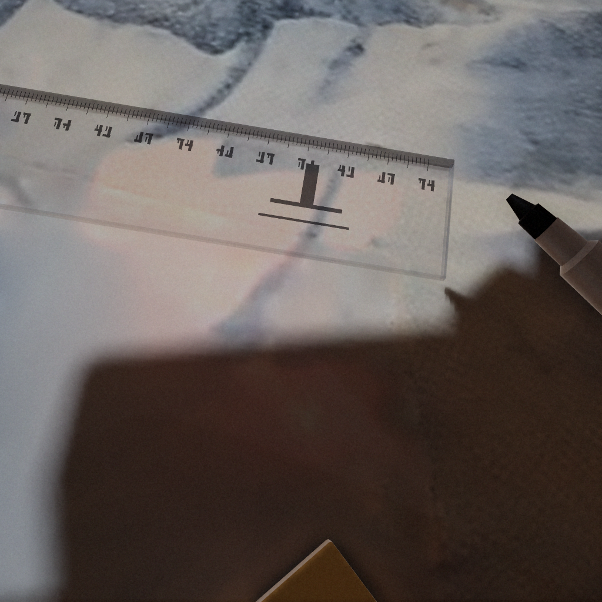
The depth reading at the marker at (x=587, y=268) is nine centimetres.
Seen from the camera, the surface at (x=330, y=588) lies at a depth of ten centimetres.
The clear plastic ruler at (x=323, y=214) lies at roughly twelve centimetres from the camera.
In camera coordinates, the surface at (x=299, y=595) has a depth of ten centimetres.
